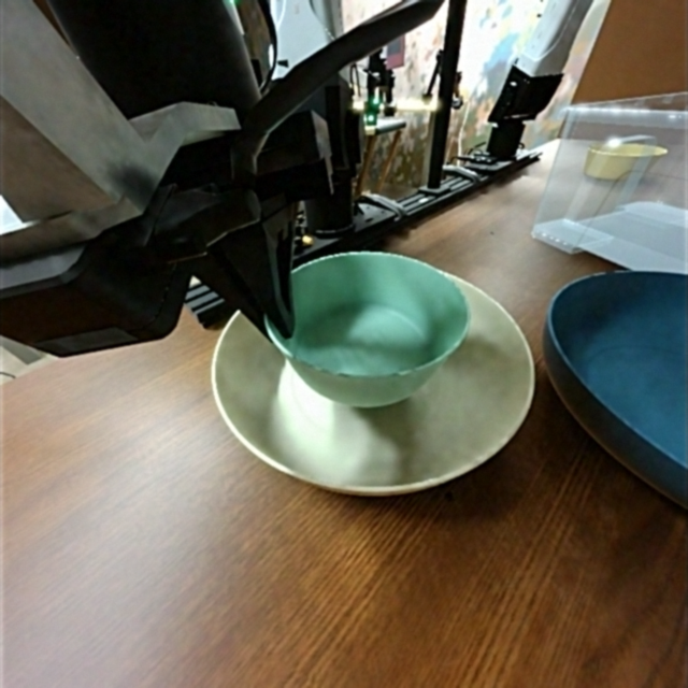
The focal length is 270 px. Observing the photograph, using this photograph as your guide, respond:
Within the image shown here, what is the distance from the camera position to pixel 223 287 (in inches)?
5.12

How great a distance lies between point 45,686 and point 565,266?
19.65 inches

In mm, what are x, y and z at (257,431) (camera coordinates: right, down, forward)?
(-53, 53, 161)

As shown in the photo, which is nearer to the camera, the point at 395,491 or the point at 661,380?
the point at 395,491

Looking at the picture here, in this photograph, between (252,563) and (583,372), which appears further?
(583,372)

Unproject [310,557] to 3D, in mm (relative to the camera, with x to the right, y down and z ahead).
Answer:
(-17, 108, 134)

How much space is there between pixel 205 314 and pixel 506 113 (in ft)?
2.155

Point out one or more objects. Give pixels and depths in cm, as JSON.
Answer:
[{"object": "mint green small bowl", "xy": [400, 319], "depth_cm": 21.0}]

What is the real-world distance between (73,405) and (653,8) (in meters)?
1.378

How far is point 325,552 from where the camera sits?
0.136 meters

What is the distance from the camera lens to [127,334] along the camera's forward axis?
66 millimetres

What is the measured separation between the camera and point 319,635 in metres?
0.115

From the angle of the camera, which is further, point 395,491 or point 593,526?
point 593,526

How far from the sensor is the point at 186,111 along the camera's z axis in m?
0.068

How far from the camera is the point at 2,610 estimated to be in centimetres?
12.7

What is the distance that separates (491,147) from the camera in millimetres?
562

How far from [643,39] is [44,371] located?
1388 mm

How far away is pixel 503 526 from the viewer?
13.9cm
